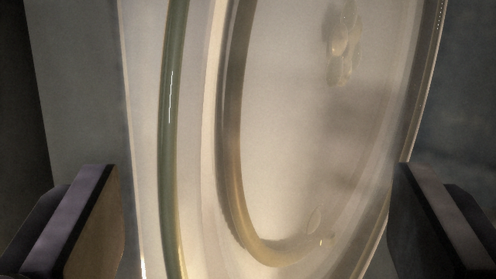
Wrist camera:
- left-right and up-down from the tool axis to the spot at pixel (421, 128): 11.6 centimetres to the right, 9.1 centimetres down
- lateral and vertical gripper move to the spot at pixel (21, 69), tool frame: 6.1 centimetres to the left, 1.8 centimetres up
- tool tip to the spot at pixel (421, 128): 27.7 centimetres
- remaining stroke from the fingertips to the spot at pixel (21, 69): 3.2 centimetres
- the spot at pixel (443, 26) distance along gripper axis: 23.2 centimetres
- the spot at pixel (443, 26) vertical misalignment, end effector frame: 2.1 centimetres down
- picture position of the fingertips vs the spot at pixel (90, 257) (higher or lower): higher
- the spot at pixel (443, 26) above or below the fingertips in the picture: above
